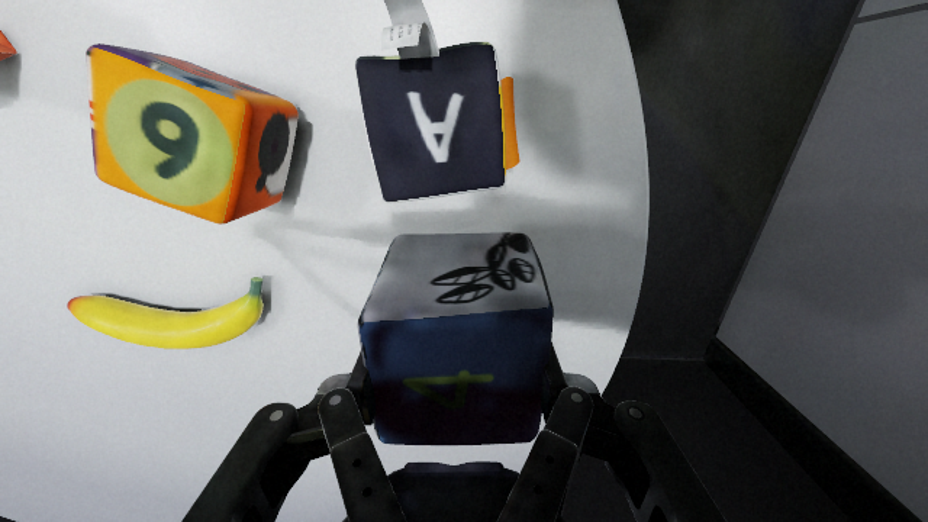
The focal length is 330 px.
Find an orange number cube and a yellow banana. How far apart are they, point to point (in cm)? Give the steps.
Orange number cube: at (218, 157), depth ≈ 18.7 cm
Yellow banana: at (180, 329), depth ≈ 29.5 cm
Offset in the image plane ≈ 16.7 cm
Depth offset = 29.5 − 18.7 = 10.8 cm
Total distance = √(offset in the image plane² + depth offset²) = √(16.7² + 10.8²) = 19.9 cm
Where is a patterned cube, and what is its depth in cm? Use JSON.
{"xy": [464, 382], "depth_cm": 13.4}
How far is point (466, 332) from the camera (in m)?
0.123
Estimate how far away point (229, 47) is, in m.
0.231
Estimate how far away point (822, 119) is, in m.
0.885
